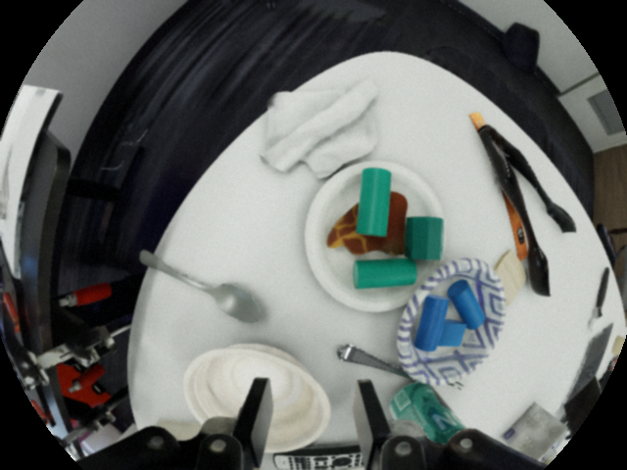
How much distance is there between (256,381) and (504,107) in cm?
187.2

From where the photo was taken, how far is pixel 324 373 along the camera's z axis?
0.759 ft

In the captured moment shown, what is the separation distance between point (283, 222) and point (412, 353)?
19.9 cm

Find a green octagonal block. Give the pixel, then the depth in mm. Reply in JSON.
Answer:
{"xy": [420, 239], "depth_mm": 194}

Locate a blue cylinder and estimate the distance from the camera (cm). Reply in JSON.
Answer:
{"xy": [462, 297], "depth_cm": 20.2}

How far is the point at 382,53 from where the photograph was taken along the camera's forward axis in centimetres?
23.0

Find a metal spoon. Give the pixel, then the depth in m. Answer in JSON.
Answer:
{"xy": [230, 297], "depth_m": 0.228}

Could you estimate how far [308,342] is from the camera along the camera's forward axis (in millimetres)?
231

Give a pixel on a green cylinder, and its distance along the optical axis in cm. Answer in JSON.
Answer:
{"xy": [376, 196], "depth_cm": 18.8}

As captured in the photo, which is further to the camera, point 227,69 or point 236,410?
point 227,69

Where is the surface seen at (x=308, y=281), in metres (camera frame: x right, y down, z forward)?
(-0.006, 0.048, 0.230)

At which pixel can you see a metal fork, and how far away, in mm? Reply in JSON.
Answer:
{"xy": [347, 352], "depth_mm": 228}

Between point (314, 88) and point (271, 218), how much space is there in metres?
0.163

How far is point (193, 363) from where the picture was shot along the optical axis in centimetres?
16.9

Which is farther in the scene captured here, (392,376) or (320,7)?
(320,7)

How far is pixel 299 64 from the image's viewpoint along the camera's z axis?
97.5cm

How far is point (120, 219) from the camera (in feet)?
3.178

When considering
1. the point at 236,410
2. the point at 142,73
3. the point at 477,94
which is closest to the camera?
the point at 236,410

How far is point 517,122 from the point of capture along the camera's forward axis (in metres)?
0.991

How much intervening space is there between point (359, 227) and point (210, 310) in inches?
7.31

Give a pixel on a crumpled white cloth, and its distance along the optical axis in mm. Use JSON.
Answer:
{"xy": [286, 136], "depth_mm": 225}

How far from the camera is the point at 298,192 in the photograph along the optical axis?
0.754 feet

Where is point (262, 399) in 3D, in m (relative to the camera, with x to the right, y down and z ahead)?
(-0.019, 0.061, 0.068)
